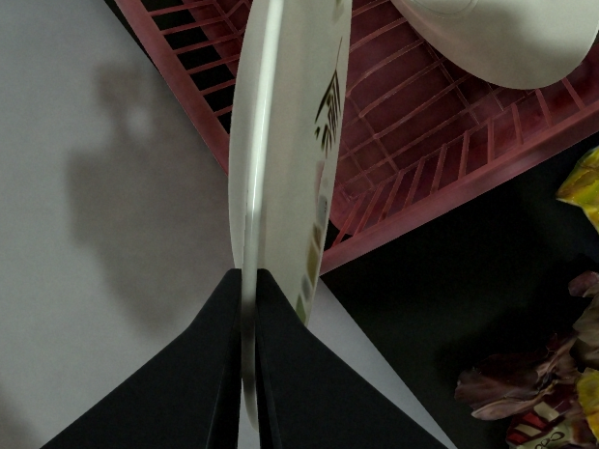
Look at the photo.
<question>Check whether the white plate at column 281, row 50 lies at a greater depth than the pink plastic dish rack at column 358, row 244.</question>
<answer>nope</answer>
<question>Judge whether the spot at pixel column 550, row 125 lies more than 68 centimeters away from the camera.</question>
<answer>nope</answer>
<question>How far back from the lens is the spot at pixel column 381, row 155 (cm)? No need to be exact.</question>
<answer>46 centimeters</answer>
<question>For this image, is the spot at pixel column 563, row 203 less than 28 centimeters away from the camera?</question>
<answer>nope</answer>
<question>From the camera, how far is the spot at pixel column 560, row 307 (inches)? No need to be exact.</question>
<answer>17 inches</answer>
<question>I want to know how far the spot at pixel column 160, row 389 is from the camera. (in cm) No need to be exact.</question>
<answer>6 centimeters</answer>
